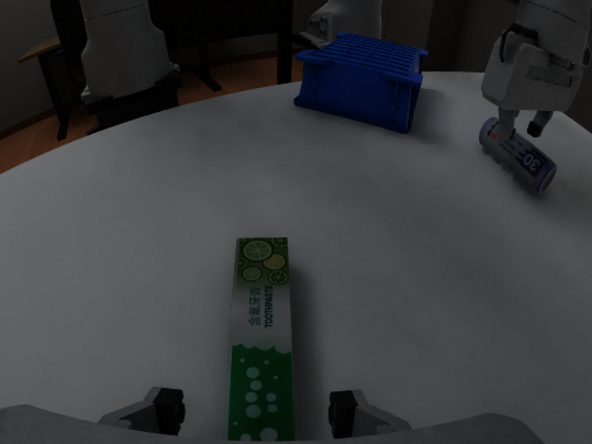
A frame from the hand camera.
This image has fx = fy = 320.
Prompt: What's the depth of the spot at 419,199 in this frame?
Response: Approximately 29.6 centimetres.

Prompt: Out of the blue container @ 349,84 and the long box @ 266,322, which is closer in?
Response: It's the long box.

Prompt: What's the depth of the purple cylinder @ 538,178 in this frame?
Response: The purple cylinder @ 538,178 sits about 30.6 centimetres away.

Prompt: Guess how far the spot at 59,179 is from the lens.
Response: 30.1 centimetres or so.

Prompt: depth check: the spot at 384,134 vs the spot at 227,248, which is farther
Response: The spot at 384,134 is the more distant one.

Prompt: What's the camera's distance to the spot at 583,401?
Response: Roughly 14.8 centimetres from the viewpoint.

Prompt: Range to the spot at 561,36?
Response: That's 21.1 centimetres.

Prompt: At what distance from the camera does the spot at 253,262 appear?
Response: 19.8 centimetres, roughly.

